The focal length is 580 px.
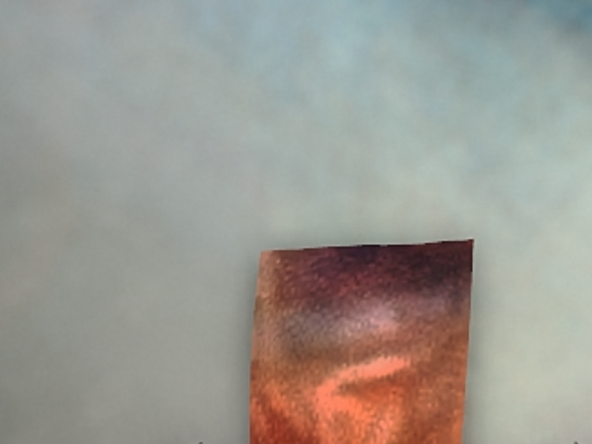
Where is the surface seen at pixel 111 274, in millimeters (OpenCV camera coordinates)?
(-51, 15, 187)

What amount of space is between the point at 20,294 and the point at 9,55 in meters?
0.092

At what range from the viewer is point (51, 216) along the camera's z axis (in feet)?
0.655

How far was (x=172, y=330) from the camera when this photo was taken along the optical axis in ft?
0.577

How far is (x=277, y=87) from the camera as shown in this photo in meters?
0.204

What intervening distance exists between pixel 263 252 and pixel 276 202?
0.062ft

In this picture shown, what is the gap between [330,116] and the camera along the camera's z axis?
195mm

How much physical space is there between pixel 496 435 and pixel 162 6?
188mm

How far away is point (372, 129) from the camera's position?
7.48 inches

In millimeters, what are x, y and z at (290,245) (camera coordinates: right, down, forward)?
(0, 7, 179)

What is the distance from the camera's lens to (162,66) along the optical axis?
0.217m

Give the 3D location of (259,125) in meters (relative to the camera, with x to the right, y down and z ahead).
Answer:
(-0.010, -0.032, 0.199)

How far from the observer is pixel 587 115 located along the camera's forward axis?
0.176 metres

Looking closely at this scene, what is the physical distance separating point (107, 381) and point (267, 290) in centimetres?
4.8

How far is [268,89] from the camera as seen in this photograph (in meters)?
0.204

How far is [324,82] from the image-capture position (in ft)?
0.661

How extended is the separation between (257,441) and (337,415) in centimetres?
2.2
